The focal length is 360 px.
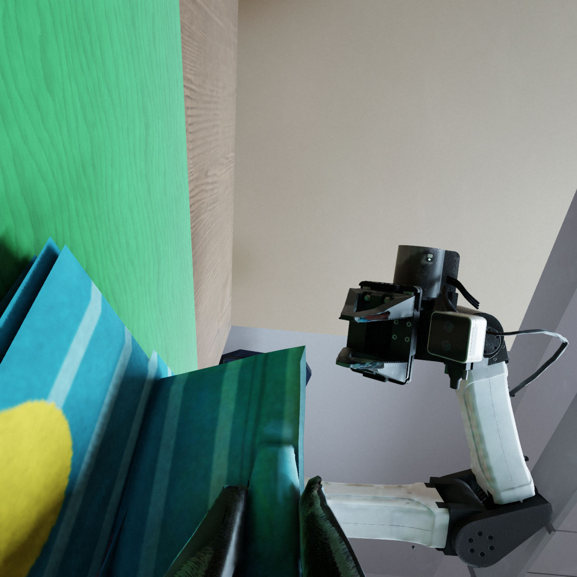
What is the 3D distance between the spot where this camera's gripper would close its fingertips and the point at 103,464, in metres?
0.05

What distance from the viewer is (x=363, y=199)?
83.1cm

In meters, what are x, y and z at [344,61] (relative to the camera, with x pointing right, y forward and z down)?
(0.112, 0.720, -0.454)

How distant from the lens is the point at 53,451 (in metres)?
0.08

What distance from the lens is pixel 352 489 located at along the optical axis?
47.8 centimetres

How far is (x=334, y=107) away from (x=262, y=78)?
0.16 metres

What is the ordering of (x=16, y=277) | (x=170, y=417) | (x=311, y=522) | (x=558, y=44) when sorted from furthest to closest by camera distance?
(x=558, y=44), (x=170, y=417), (x=16, y=277), (x=311, y=522)

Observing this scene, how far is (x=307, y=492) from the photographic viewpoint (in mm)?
80

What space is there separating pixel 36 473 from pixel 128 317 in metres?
0.09

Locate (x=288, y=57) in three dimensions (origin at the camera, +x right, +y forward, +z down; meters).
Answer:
(0.000, 0.720, -0.462)

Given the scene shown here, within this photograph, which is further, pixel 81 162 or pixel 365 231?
pixel 365 231

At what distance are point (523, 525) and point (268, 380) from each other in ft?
1.64

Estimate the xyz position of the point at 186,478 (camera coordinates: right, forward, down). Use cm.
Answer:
(-3.3, 11.5, 6.1)

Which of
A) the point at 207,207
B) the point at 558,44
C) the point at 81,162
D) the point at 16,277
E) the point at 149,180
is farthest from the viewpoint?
the point at 558,44

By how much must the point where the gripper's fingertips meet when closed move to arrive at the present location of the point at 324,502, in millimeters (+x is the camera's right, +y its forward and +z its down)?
(12, -10, -6)

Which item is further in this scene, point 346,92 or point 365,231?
point 365,231

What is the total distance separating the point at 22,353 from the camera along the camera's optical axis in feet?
0.24

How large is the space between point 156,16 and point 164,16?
1.1 centimetres

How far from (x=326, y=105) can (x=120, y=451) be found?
2.567 feet

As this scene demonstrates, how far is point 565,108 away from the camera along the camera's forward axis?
74.1 centimetres

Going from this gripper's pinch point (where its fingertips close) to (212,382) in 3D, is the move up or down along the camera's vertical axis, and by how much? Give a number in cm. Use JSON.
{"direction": "up", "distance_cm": 1.9}

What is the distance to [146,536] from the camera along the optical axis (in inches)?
4.46

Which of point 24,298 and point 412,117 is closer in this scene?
point 24,298

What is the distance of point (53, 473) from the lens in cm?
8.3

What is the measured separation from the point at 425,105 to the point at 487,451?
2.154ft

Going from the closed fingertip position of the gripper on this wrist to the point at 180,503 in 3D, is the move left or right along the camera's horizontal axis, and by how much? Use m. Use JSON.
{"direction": "left", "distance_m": 0.030}

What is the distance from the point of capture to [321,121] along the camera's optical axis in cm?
76.6
